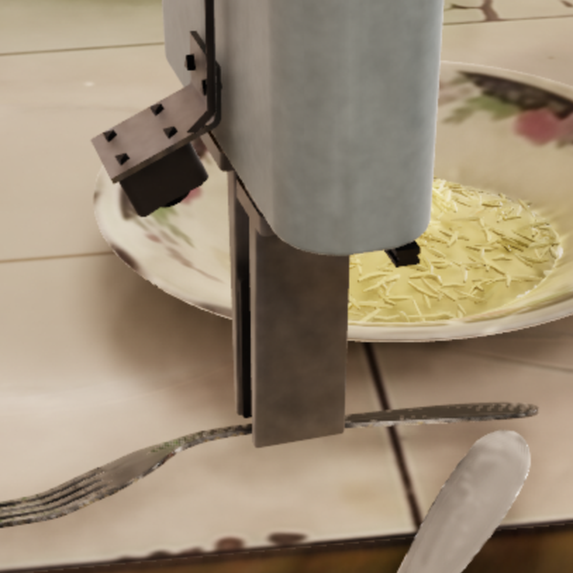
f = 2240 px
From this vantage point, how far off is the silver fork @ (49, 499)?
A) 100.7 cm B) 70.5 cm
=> B)
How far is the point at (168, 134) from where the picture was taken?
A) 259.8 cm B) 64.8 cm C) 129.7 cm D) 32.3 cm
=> B)
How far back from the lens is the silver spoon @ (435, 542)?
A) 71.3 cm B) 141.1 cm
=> A)
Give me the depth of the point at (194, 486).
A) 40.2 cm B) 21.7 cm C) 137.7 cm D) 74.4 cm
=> D)
